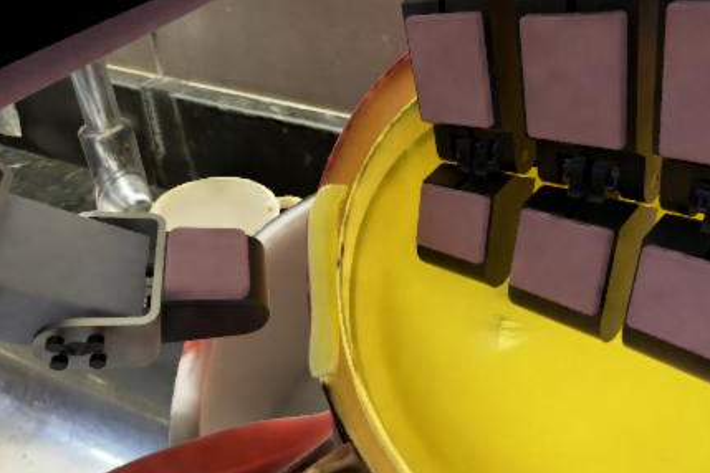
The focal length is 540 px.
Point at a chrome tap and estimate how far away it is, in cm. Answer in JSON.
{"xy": [105, 131], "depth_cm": 37.5}
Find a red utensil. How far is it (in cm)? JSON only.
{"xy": [249, 467], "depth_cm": 15.3}
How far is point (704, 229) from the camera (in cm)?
11.1
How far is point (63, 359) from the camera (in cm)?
12.7
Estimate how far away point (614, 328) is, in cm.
13.3
